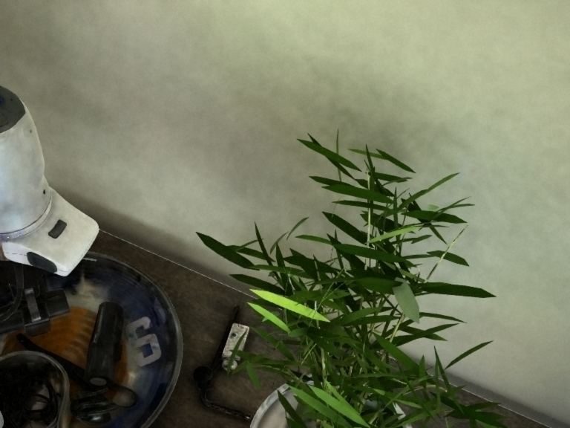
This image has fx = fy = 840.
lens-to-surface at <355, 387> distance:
60 centimeters
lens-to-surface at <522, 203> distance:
78 centimeters
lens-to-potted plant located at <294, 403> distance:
85 centimeters
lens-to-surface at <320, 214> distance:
93 centimeters
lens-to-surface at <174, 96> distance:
88 centimeters
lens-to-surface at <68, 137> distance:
102 centimeters
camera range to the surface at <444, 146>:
77 centimeters
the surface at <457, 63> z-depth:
69 centimeters
